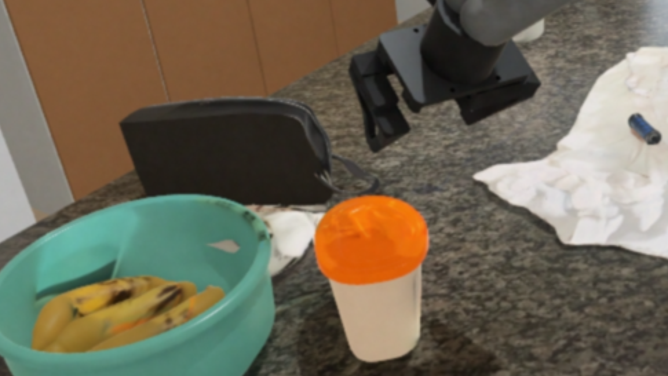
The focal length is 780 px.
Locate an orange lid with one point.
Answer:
[361, 241]

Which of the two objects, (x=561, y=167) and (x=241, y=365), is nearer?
(x=241, y=365)

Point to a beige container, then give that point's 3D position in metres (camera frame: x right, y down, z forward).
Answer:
[380, 321], at (0.040, 0.114, 0.667)

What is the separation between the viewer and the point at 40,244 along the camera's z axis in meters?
0.789

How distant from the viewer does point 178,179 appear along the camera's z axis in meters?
0.969

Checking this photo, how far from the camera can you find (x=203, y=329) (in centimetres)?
63.5

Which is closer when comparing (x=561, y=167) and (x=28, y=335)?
(x=28, y=335)

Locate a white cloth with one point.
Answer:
(580, 185)

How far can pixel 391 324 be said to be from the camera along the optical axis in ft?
2.199

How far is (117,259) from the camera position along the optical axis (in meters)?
0.836

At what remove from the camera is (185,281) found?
0.807 meters

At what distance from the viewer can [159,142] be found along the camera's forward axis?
37.32 inches

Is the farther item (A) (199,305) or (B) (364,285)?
(A) (199,305)

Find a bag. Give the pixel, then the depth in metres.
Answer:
[277, 165], 0.918 metres

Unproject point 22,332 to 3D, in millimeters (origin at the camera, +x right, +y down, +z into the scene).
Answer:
(-292, 136, 750)

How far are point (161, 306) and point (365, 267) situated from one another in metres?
0.234

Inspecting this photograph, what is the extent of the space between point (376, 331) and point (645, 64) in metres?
0.741

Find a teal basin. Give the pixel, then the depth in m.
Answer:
[156, 245], 0.843 m

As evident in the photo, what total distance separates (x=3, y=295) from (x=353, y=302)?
329mm

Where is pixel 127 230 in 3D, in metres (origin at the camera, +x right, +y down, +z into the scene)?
(-0.218, 0.045, 0.837)

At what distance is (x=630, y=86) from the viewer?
111.6 centimetres

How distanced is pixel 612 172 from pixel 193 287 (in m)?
0.494
